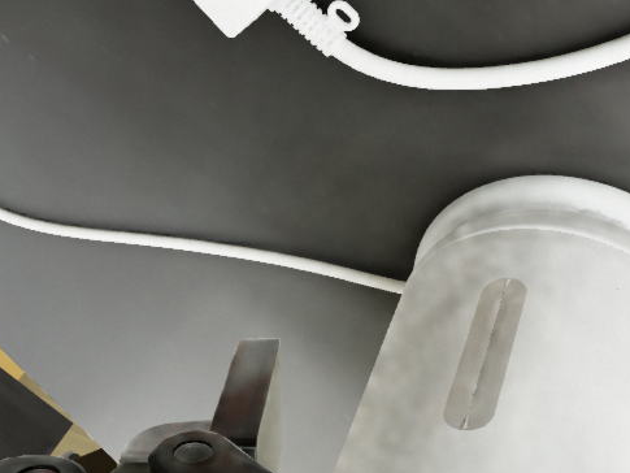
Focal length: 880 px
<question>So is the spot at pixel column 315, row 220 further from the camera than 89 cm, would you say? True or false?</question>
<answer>False.</answer>
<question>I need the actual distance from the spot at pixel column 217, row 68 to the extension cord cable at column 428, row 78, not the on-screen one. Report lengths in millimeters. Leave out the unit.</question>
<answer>102</answer>
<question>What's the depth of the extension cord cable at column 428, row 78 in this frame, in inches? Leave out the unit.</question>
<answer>13.6</answer>
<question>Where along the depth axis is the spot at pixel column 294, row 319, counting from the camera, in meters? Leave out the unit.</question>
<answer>0.479</answer>
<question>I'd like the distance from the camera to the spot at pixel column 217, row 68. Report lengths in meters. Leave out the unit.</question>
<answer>0.397</answer>
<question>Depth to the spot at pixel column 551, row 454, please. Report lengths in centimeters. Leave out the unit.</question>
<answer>25.9</answer>
